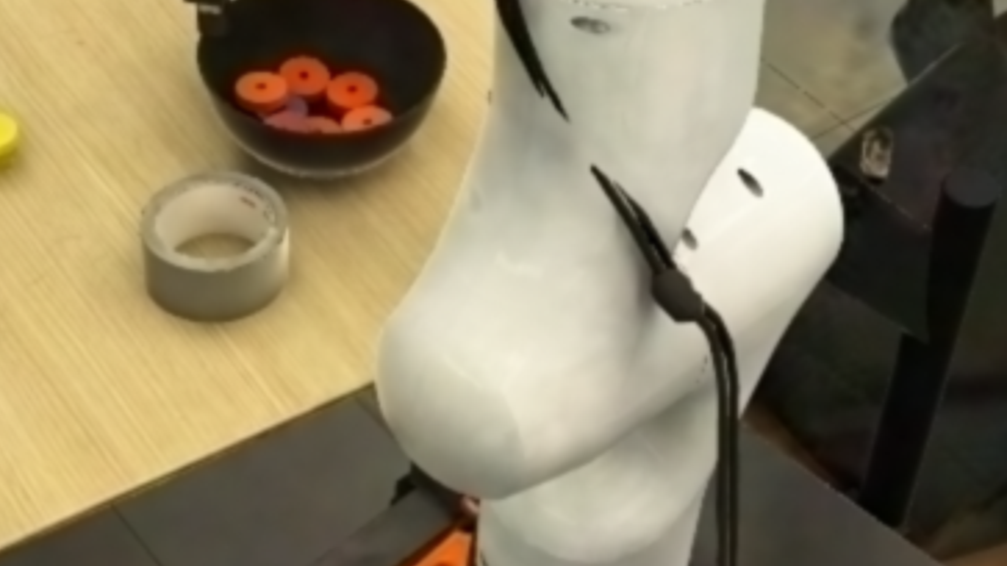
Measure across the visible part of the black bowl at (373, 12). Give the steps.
Actual size ≈ 16.9 cm
Opposite edges: (200, 76), (443, 76)
Apparent size = 443 - 200 = 243 px
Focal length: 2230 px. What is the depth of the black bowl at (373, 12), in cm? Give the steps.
Distance = focal length · actual size / apparent size = 2230 · 16.9 / 243 = 155.1 cm
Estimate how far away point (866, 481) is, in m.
1.441
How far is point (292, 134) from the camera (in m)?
1.471
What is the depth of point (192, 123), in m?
1.575
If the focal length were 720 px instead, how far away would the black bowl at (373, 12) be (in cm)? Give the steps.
Distance = focal length · actual size / apparent size = 720 · 16.9 / 243 = 50.1 cm
